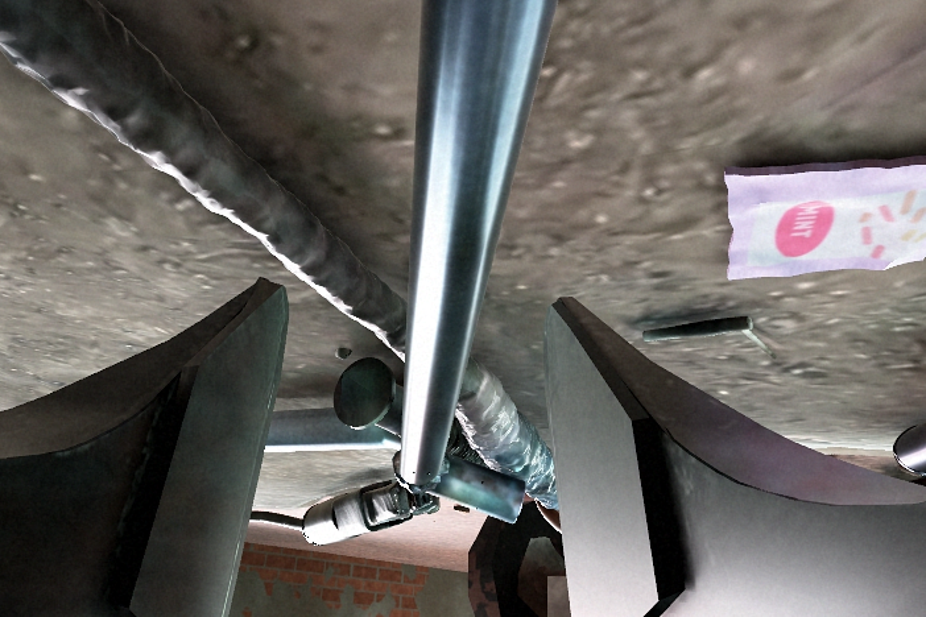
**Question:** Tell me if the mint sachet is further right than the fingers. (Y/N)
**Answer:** Y.

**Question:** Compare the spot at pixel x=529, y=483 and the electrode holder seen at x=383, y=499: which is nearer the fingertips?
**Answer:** The spot at pixel x=529, y=483.

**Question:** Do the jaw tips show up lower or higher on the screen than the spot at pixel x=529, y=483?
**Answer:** Higher.

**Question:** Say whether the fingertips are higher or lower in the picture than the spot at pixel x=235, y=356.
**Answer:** Higher.

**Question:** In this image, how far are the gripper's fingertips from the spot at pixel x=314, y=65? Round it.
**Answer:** 5 cm.

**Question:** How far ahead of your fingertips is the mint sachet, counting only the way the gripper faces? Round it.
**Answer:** 3 cm.

